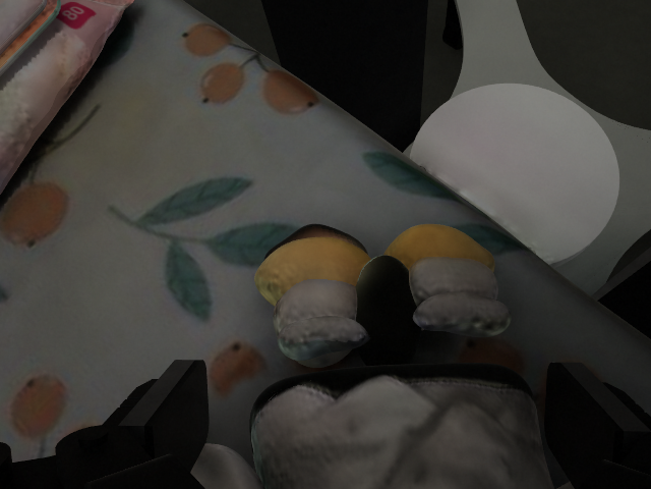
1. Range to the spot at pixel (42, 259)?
Approximately 233mm.
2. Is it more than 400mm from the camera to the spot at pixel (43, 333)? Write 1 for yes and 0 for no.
0
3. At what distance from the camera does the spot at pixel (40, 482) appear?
Approximately 97mm.
